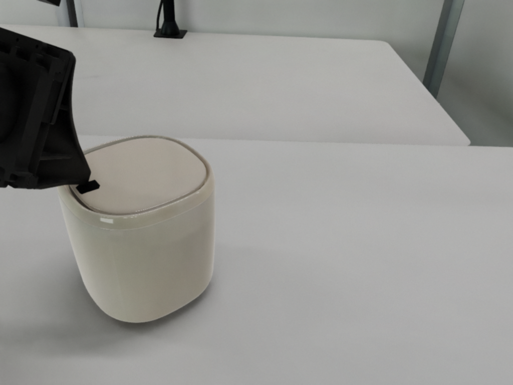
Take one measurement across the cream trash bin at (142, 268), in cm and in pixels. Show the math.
True span ≈ 17.8 cm
Opposite edges: (124, 137), (168, 313)
Span in the image = sqrt((168 - 124)^2 + (313 - 137)^2) = 181 px
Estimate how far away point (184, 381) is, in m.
0.411
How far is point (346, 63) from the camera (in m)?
1.120
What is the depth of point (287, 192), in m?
0.658
